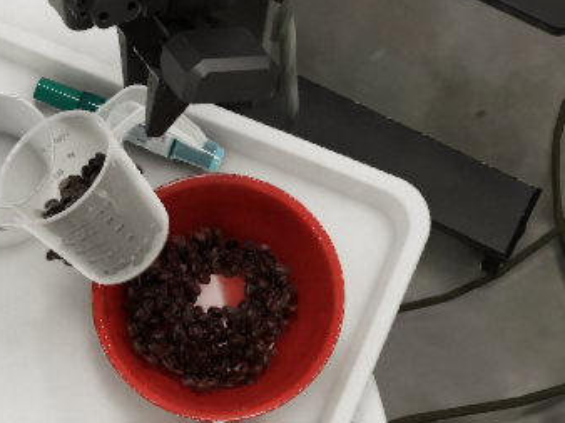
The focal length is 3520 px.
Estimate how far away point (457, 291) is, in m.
3.058
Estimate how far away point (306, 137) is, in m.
3.033
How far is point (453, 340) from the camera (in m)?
3.054
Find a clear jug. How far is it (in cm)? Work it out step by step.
Position in the image: (109, 239)
Edges: (58, 113), (85, 275)
Span in pixels = sqrt((85 - 58)^2 + (275 - 113)^2) = 164 px
Real span: about 10.3 cm
Depth = focal length * real span / span in pixels = 3520 * 10.3 / 164 = 221.1 cm
